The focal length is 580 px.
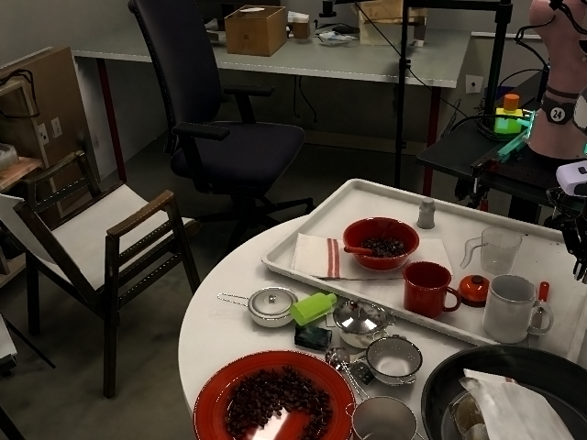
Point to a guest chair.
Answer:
[93,267]

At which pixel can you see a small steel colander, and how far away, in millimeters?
(405, 357), 1028 millimeters

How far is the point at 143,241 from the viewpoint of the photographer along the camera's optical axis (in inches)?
71.06

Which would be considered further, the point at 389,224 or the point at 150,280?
the point at 150,280

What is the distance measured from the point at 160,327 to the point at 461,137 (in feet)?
4.26

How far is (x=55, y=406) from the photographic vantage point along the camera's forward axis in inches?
74.80

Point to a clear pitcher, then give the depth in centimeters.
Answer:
(503, 244), 125.1 centimeters

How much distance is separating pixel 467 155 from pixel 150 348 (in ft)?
4.25

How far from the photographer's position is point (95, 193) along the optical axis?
2194 millimetres

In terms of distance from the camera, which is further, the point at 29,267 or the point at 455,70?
the point at 455,70

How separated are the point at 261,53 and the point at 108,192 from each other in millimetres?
992

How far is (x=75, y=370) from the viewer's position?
203.3cm

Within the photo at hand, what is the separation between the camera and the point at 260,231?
276.7 cm

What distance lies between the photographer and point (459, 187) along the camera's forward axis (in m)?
1.66

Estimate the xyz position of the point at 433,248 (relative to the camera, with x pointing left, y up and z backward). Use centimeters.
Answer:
(-31.7, -6.6, -131.8)

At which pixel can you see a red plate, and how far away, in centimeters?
(331,382), 97.8 centimeters

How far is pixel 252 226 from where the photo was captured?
2611 millimetres

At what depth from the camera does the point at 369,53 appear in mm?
2676

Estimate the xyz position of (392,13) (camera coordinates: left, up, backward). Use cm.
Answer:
(-44.5, 93.3, -262.2)

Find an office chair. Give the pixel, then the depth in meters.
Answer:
[178, 64], 2.366 meters

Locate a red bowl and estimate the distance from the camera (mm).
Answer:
[362,230], 1326 mm

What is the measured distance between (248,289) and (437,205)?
54.6 centimetres

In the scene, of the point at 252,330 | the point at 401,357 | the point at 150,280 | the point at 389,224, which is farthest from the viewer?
the point at 150,280
